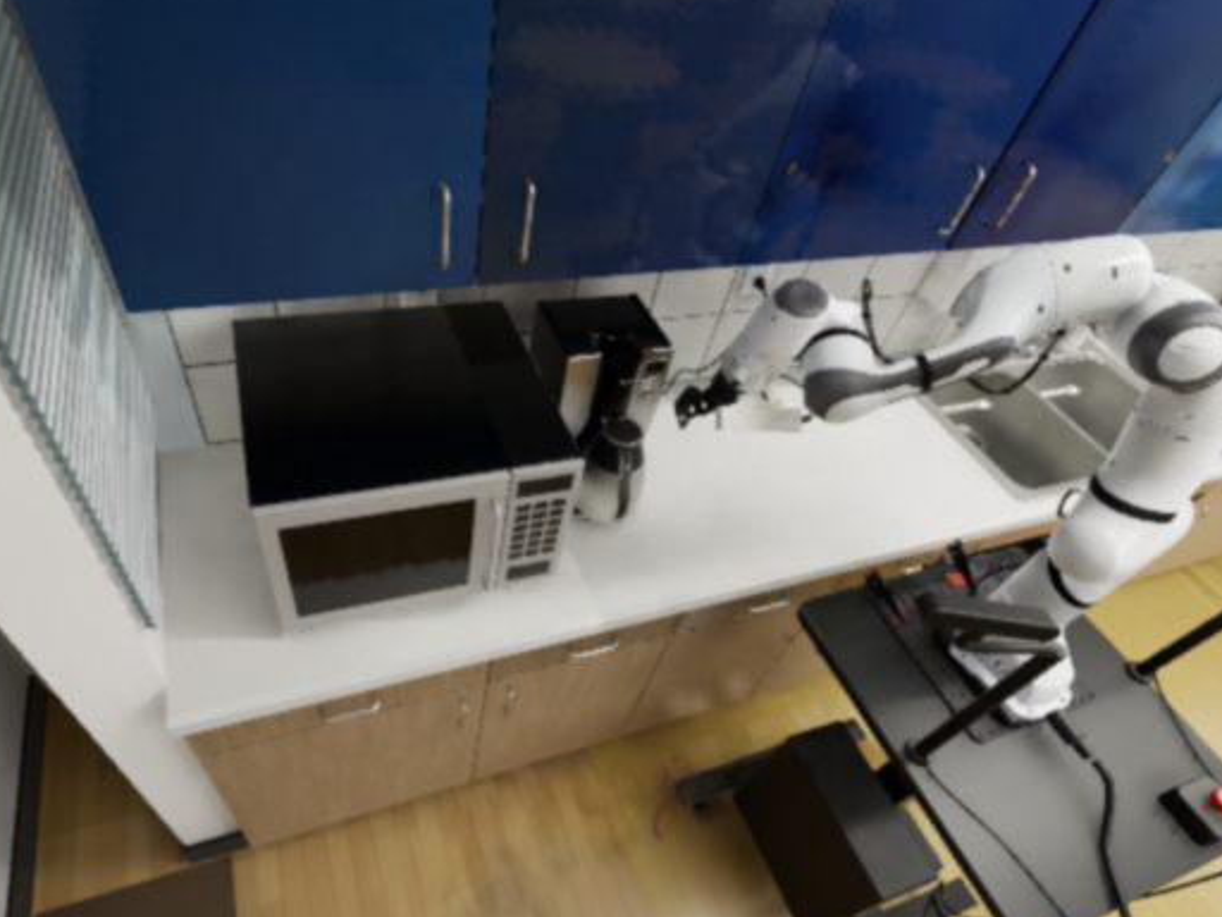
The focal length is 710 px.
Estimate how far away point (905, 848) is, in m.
1.488
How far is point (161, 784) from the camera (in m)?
1.400
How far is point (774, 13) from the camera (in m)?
0.844
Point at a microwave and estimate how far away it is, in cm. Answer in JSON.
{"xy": [414, 428], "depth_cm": 112.9}
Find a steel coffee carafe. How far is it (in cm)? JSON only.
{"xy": [612, 485], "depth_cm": 141.2}
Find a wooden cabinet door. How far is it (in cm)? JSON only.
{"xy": [600, 686], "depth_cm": 166.0}
